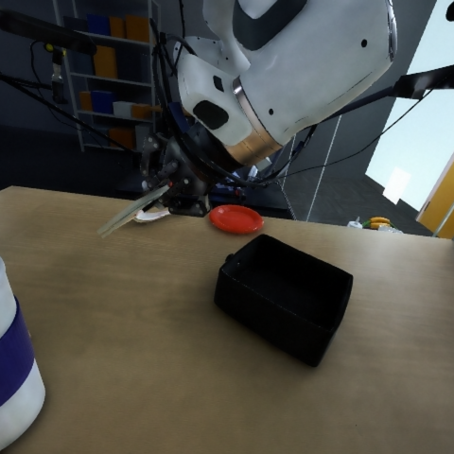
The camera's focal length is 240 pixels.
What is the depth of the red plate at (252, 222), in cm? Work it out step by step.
Real size: about 13.1 cm
Opposite edges: (209, 219), (262, 219)
Size in the image = 262 - 209 = 53 px
Distance = focal length * real size / size in the image = 240 * 13.1 / 53 = 59.3 cm
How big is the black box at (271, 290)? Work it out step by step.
Real size: about 16.8 cm
Opposite edges: (221, 265), (340, 325)
Size in the image = sqrt((340 - 221)^2 + (325 - 265)^2) = 133 px
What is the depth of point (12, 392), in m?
0.184
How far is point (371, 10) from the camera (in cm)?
18.2
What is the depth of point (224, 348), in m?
0.306
